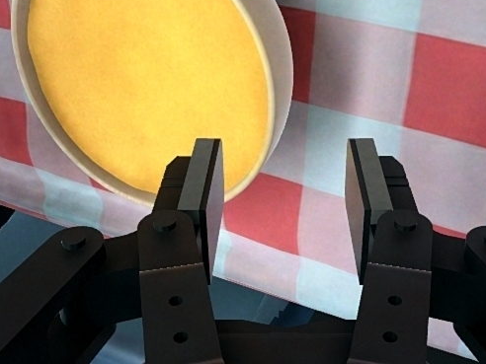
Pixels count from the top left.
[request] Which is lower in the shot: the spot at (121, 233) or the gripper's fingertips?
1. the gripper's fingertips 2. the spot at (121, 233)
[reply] 2.
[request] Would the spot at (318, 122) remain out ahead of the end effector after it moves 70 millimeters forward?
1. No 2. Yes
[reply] 2.
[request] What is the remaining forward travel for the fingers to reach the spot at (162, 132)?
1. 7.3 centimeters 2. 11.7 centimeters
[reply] 1.
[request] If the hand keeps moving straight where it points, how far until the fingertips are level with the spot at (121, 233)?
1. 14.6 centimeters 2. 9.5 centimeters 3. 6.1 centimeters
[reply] 1.
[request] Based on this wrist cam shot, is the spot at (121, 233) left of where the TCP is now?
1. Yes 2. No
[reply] 1.
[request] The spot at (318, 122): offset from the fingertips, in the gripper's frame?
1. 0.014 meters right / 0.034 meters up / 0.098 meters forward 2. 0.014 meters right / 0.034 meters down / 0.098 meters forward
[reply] 2.
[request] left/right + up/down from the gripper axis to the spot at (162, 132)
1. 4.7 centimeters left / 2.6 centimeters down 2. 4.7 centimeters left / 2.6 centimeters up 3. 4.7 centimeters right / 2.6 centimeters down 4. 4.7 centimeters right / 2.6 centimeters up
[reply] 1.
